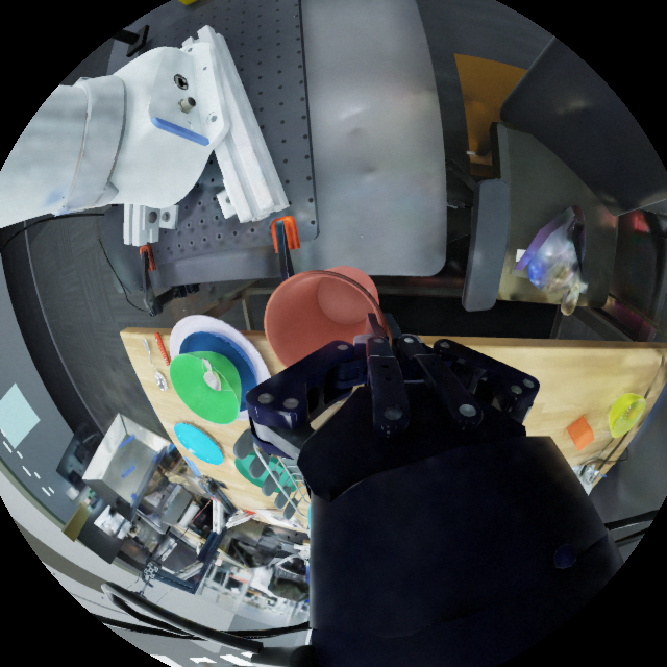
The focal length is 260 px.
In the actual world, pixel (243,339) is how far from the green bowl at (200,392) in m? Answer: 0.166 m.
The orange block at (576,433) or the bright blue plate at (191,438), which one's closer? Answer: The orange block.
Which lies at the greater depth: the green bowl at (200,392) or pixel (376,509)? Answer: The green bowl at (200,392).
Which is more close to camera, the yellow-green bowl at (610,417) or pixel (435,376)? Answer: Pixel (435,376).
